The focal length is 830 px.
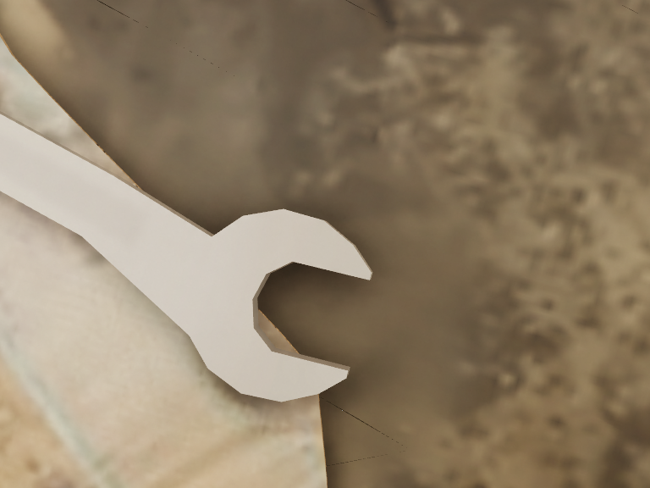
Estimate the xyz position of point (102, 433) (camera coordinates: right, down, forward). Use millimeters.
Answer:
(-61, 52, 229)

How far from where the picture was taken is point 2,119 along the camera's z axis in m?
0.22

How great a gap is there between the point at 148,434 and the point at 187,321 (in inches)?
1.39

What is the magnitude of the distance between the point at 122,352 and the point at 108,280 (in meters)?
0.02

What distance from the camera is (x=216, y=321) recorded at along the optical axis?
21.7cm

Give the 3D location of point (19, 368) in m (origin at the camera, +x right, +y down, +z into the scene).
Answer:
(-0.085, 0.034, 0.232)

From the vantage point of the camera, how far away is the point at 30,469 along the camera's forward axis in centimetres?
23.2

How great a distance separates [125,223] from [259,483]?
0.08 metres

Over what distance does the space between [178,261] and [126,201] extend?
0.069 feet

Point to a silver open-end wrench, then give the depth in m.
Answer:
(26,161), 0.223 m

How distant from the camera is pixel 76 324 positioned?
0.23 metres

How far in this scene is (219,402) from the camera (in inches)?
8.86

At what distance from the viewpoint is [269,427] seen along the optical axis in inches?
8.80

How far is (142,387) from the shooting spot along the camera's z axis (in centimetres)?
22.8

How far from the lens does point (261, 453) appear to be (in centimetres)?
22.4
